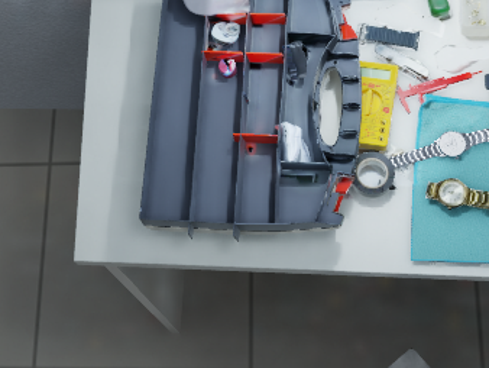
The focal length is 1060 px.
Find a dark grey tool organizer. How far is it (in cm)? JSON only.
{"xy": [232, 184], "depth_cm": 146.3}
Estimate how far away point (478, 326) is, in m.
2.096
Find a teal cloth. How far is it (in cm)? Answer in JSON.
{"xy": [469, 228], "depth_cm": 143.2}
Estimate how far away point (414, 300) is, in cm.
213.5
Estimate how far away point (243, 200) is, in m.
1.451
